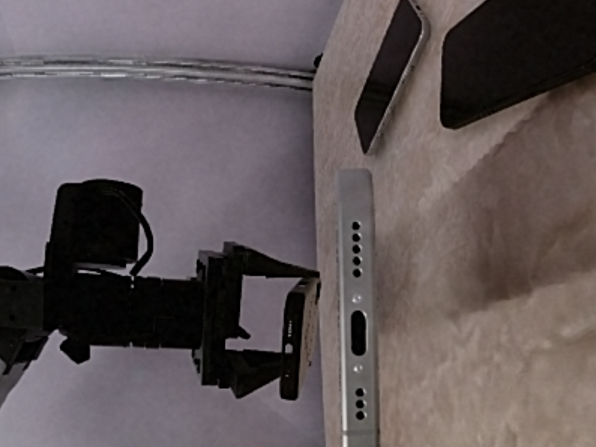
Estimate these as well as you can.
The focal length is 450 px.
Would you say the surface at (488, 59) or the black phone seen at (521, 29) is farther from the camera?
The surface at (488, 59).

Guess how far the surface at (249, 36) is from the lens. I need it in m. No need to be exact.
~0.72 meters.

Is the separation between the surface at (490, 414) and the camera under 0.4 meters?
Yes.

